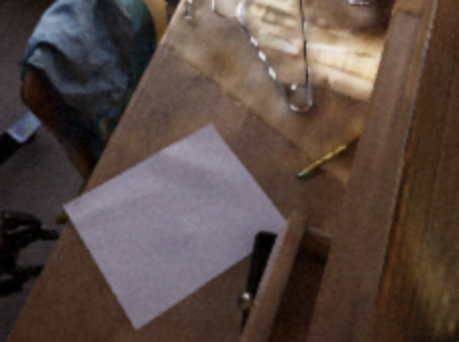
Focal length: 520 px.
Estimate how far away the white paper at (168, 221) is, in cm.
81.4
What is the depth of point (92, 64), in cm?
92.8
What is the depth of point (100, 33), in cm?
95.0
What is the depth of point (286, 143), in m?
0.879
